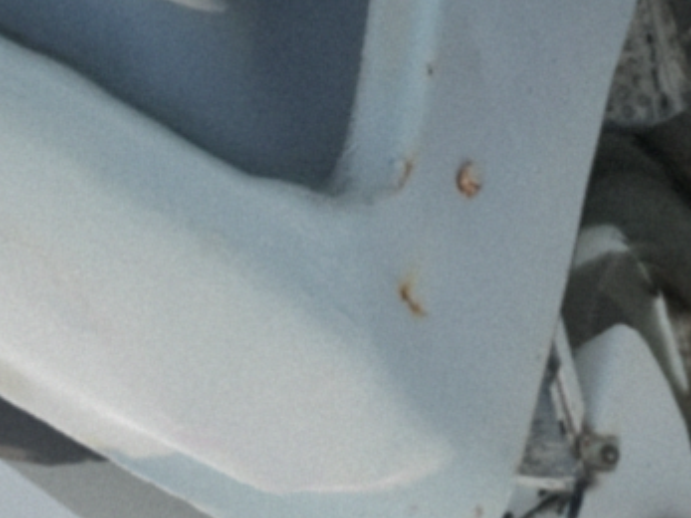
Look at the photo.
- How far do you reckon the spot at (604, 24) is from the spot at (212, 497) (cm)?
- about 25.7 centimeters
- How far do you reckon the spot at (56, 136) is from the spot at (216, 455) (cm)?
- about 8.4 centimeters
- How far do you reckon the spot at (291, 331) is from the spot at (273, 303) (cm)?
- about 0.9 centimeters
- Less than 40 centimeters between the lens and the spot at (216, 455)? (Y/N)
- Y
- how much further back is the spot at (604, 24) compared to the spot at (212, 497)
I need it in cm.
- about 11.0 centimeters
- what depth is the spot at (273, 303) at
I need it in cm.
- about 23.9 centimeters
